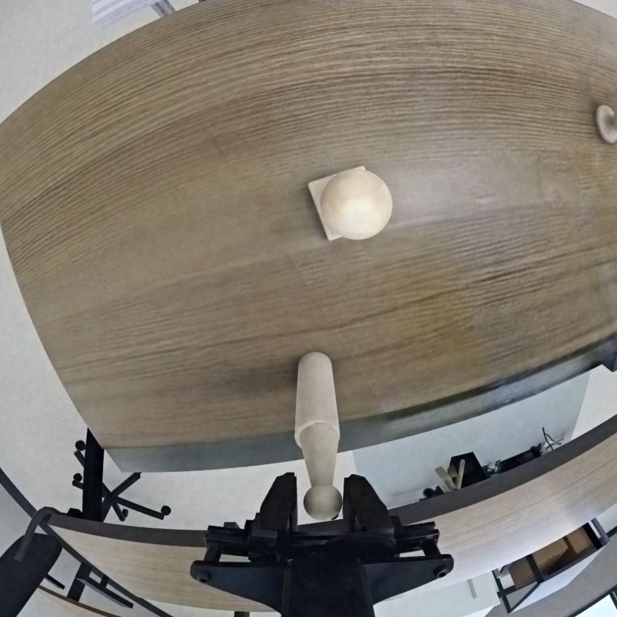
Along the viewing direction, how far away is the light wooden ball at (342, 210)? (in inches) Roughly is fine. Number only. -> 6
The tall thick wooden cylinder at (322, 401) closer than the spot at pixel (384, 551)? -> No.
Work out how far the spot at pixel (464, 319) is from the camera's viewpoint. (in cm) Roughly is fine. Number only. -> 26
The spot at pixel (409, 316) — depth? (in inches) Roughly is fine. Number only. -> 10
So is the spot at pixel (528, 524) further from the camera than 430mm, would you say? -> No.
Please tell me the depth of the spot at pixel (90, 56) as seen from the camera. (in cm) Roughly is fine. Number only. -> 17
